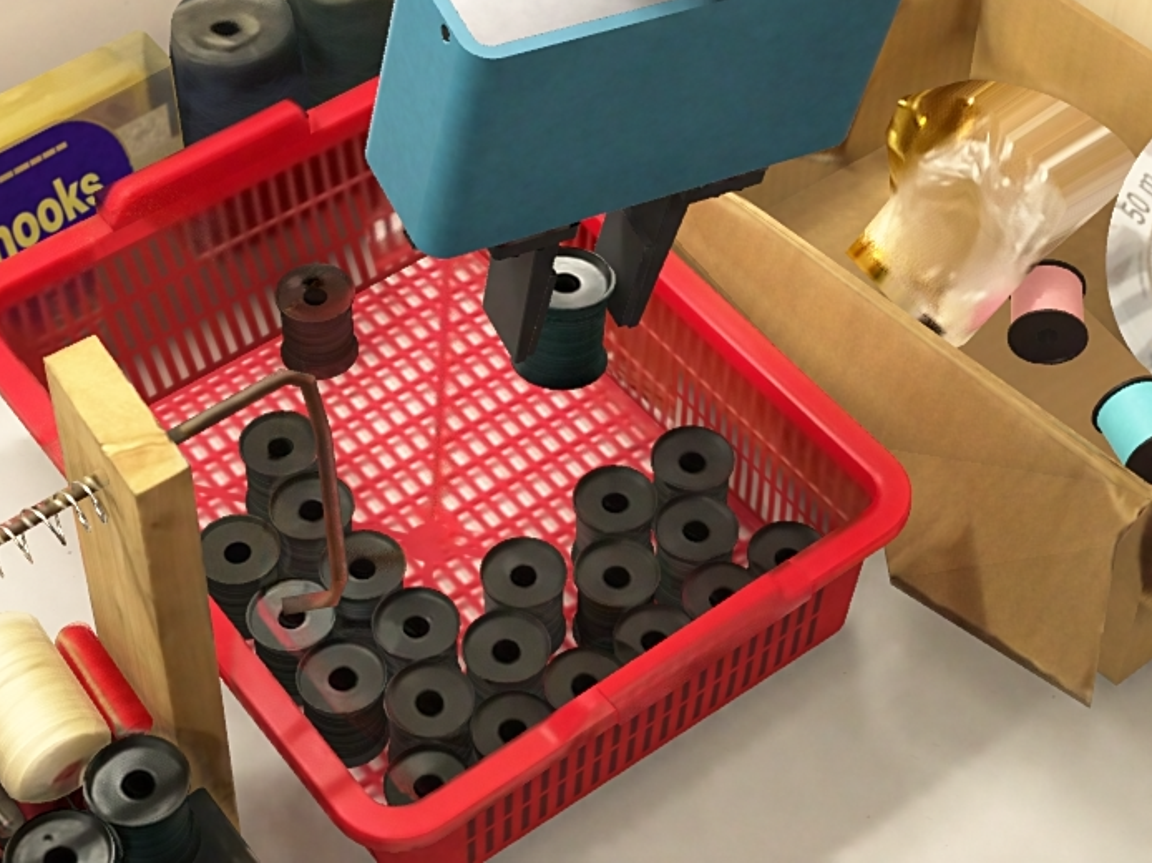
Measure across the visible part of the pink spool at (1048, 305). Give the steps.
Actual size ≈ 3.9 cm
Edge pixels: (1048, 258), (1048, 364)
Size in the image = 364 - 258 = 106 px
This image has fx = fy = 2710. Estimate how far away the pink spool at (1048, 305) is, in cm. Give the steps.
Depth = focal length * actual size / size in the image = 2710 * 3.9 / 106 = 99.7 cm
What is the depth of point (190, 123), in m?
1.018
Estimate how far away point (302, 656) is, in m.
0.910
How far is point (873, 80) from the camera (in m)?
1.061
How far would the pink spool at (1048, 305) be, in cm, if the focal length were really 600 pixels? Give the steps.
Depth = focal length * actual size / size in the image = 600 * 3.9 / 106 = 22.1 cm
